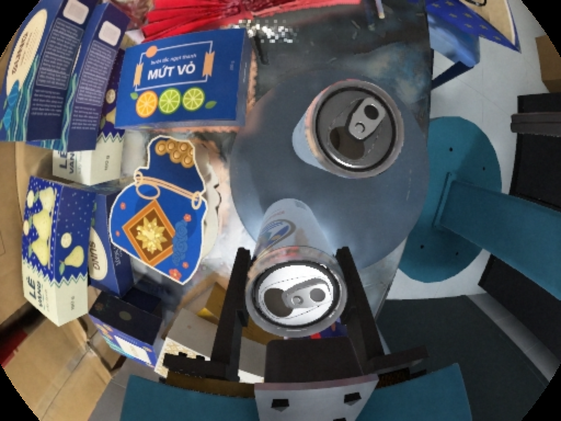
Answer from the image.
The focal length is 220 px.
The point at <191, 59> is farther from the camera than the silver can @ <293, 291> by 6 cm.
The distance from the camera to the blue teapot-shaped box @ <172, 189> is 20 cm.
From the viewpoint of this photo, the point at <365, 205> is 25 cm away.
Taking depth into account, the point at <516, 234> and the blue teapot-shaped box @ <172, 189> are 60 cm apart.
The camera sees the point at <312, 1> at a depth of 18 cm.
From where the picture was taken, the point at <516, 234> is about 26 cm away.
